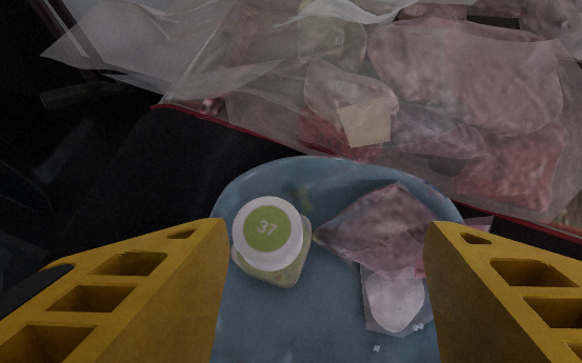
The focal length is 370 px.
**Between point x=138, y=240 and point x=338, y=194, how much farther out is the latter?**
About 13.0 centimeters further away.

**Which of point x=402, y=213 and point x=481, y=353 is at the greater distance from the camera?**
Point x=402, y=213 is farther.

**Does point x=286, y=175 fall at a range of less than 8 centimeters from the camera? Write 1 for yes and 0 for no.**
0

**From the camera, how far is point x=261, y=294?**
Close to 19.8 centimeters.

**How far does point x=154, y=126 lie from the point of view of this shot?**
It's 25.5 centimeters away.

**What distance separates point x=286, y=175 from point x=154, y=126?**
It's about 10.6 centimeters.

